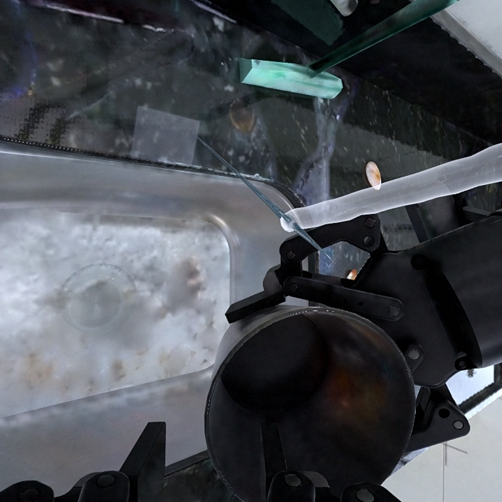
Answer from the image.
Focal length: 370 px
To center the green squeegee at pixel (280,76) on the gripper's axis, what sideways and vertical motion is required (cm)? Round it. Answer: right by 5, then up by 27
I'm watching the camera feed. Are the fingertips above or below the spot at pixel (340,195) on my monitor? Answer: below
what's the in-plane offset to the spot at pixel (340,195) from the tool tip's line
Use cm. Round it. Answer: right by 14, then up by 16
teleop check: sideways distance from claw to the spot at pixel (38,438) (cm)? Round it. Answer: left by 21
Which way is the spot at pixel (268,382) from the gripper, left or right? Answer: right
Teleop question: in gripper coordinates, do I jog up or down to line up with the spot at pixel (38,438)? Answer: down
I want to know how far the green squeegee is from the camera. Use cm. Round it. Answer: 41
